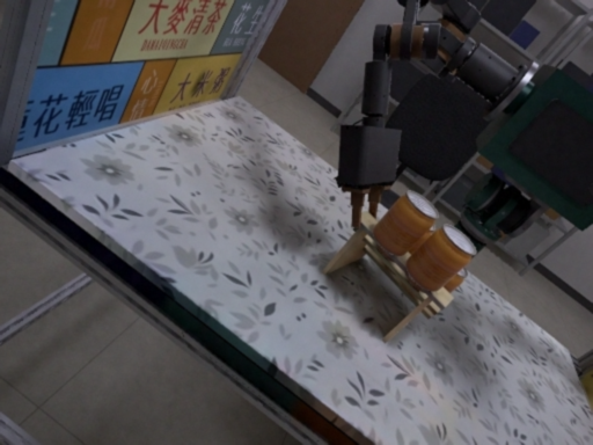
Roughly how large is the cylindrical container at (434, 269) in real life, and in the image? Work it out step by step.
Real size: about 10.5 cm
Edges: (416, 282), (464, 234)
Size in the image = sqrt((464 - 416)^2 + (282 - 234)^2) = 68 px
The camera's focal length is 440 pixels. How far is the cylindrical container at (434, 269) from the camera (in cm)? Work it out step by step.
Depth = focal length * real size / size in the image = 440 * 10.5 / 68 = 67.9 cm
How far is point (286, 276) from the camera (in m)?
0.709
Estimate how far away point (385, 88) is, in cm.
67.6
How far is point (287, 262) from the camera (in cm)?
73.9
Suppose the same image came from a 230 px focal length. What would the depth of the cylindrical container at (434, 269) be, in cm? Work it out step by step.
Depth = focal length * real size / size in the image = 230 * 10.5 / 68 = 35.5 cm
